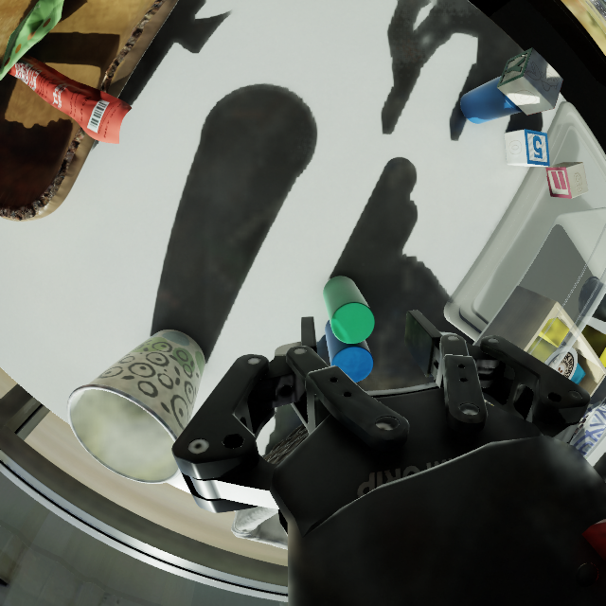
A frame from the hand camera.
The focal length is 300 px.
Q1. How far is the blue cylinder at (487,110) located from pixel (193,356)?
A1. 30.6 cm.

Q2. What's the camera depth reading for pixel (176,169)?
A2. 21.0 cm.

Q3. The cube at (526,91) or the patterned paper cup at (140,415): which one is farther away from the camera?
A3. The patterned paper cup.

Q4. Estimate how far the patterned paper cup at (140,415) lies from the cube at (526,91) in the physical scene.
A4. 37.3 cm.

